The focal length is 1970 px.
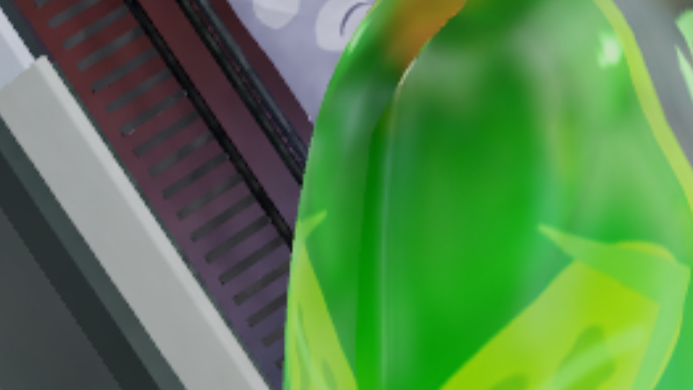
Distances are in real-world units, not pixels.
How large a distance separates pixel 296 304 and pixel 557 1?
32 millimetres

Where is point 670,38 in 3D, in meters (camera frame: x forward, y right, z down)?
(0.177, 0.029, -0.014)

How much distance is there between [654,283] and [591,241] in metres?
0.010

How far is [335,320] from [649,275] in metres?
0.030

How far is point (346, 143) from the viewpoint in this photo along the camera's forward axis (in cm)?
14.2

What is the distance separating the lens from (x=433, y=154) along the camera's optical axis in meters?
0.132

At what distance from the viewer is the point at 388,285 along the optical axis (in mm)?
131

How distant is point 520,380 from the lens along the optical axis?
14.4 cm

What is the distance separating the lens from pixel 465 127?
0.135 m

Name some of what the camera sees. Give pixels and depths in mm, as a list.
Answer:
- green sausage bag (491,272): 138 mm

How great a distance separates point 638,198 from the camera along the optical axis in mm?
159

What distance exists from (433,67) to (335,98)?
22mm

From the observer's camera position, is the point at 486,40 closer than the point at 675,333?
Yes

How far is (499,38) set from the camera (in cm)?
14.4

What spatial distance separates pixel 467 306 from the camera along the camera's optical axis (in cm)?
13.7

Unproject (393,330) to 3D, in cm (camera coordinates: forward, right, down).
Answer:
(13.3, 0.3, 0.9)

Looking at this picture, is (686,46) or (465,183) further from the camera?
(686,46)

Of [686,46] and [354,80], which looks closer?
[354,80]
